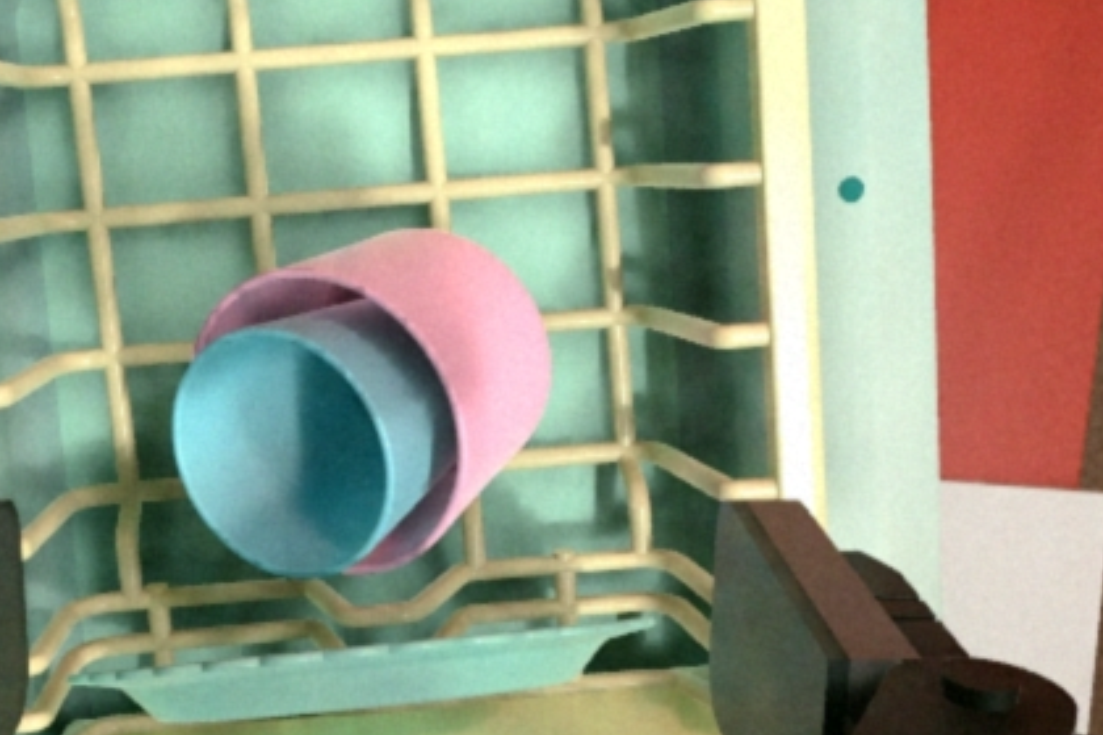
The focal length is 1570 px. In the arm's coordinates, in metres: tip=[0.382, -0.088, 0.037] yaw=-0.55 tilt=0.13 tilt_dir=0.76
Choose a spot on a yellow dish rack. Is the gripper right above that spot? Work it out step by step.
Yellow dish rack: pixel (781, 195)
Going straight down, the gripper lands at: (357, 397)
Offset right in the image ≈ 0.064 m
Offset up in the image ≈ 0.035 m
Image right, in the arm's axes = (cos(yaw), sin(yaw)) = (cos(-0.55), sin(-0.55)) = (0.853, -0.523)
Image up, in the arm's axes = (-sin(yaw), cos(yaw)) = (0.523, 0.853)
Move = offset right · image right + offset up · image up = 0.064 · (0.853, -0.523) + 0.035 · (0.523, 0.853) = (0.073, -0.004) m
Goal = tip + move = (0.382, -0.088) + (0.073, -0.004) = (0.455, -0.092) m
Distance to move = √(0.073² + (-0.004)²) = 0.073 m
Lined up (within 0.02 m)? 0.073 ≥ 0.02, so no
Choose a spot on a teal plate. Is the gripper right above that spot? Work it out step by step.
Teal plate: pixel (340, 681)
Going straight down, the gripper lands at: (357, 397)
Offset right in the image ≈ -0.003 m
Offset up in the image ≈ -0.029 m
Image right, in the arm's axes = (cos(yaw), sin(yaw)) = (cos(-0.55), sin(-0.55)) = (0.853, -0.523)
Image up, in the arm's axes = (-sin(yaw), cos(yaw)) = (0.523, 0.853)
Move = offset right · image right + offset up · image up = -0.003 · (0.853, -0.523) + (-0.029) · (0.523, 0.853) = (-0.018, -0.023) m
Goal = tip + move = (0.382, -0.088) + (-0.018, -0.023) = (0.364, -0.111) m
Distance to move = √((-0.018)² + (-0.023)²) = 0.029 m
Lined up (within 0.02 m)? 0.029 ≥ 0.02, so no
